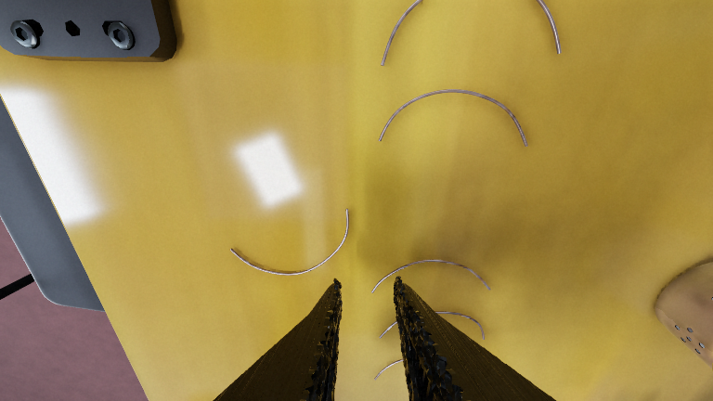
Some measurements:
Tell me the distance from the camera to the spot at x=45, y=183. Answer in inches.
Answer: Depth: 5.1 inches.
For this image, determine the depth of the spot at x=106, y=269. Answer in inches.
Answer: That's 6.0 inches.
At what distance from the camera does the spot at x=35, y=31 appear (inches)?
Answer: 3.8 inches, roughly.
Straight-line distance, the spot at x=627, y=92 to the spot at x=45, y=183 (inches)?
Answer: That's roughly 12.0 inches.
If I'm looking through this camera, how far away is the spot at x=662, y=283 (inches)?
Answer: Its depth is about 6.1 inches.
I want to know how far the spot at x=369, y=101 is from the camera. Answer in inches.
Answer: It's roughly 4.5 inches from the lens.
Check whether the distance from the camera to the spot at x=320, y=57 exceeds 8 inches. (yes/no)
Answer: No
